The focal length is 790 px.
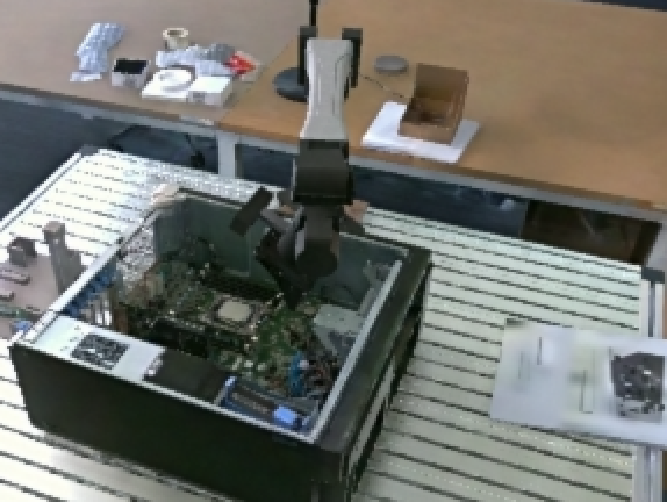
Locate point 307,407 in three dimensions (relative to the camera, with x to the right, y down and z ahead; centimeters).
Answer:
(-3.3, 19.6, 97.7)

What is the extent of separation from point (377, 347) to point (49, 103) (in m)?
1.489

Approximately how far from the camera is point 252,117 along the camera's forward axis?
202.4 cm

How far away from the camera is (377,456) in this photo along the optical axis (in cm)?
110.3

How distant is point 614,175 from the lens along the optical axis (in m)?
1.888

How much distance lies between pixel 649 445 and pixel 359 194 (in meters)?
2.092

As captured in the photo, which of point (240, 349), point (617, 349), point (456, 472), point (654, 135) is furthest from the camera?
point (654, 135)

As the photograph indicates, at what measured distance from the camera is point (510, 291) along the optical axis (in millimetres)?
1411

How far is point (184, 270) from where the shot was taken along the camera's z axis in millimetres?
1363

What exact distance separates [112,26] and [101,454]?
66.13 inches

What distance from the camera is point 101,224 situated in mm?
1499

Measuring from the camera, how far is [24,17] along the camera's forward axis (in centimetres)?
247.1

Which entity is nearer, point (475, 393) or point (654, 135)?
point (475, 393)

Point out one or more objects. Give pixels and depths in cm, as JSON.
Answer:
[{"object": "white rectangular slab", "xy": [386, 124], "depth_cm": 201.1}, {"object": "small open carton", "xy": [445, 98], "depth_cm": 202.8}, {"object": "white round holder", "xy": [159, 89], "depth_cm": 208.4}]

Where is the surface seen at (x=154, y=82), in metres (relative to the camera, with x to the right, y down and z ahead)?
(-0.476, -0.446, 2.092)

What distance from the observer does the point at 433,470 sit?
3.579 ft

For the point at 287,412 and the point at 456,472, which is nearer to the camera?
the point at 287,412

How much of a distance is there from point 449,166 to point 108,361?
1.119 meters
